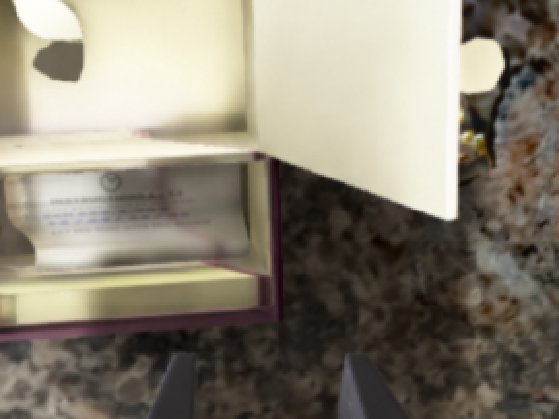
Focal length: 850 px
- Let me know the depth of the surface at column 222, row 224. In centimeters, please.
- Roughly 28.5 centimeters from the viewpoint.
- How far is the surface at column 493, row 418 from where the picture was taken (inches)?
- I'd estimate 13.3 inches.
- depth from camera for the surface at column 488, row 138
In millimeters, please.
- Roughly 310 millimeters from the viewpoint.
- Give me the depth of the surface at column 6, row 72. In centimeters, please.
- The depth is 27.4 centimeters.
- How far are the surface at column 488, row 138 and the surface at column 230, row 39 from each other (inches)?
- ~3.9 inches
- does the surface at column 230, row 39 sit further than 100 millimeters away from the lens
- yes
